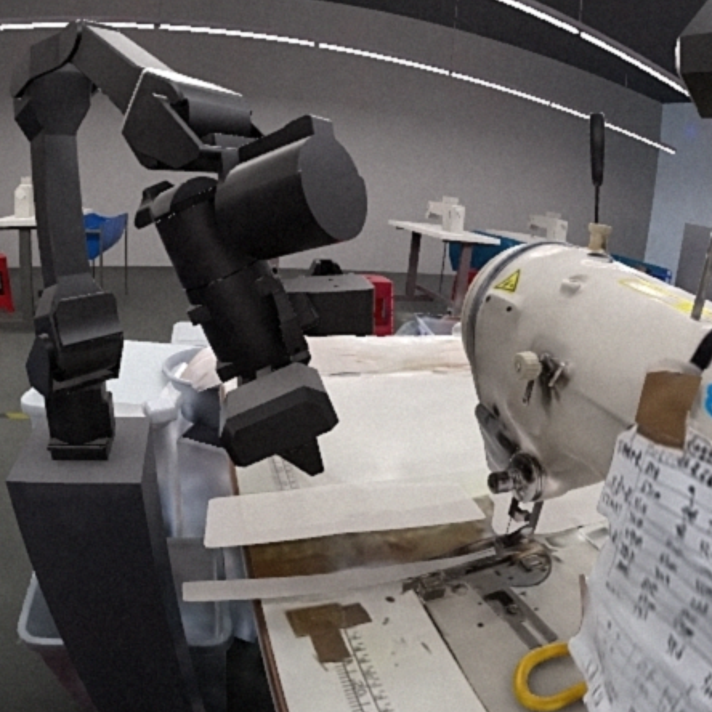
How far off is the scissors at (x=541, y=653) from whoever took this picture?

about 268 mm

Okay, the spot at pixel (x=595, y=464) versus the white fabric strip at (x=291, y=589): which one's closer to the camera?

the spot at pixel (x=595, y=464)

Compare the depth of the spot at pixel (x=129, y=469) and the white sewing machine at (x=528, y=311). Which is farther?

the spot at pixel (x=129, y=469)

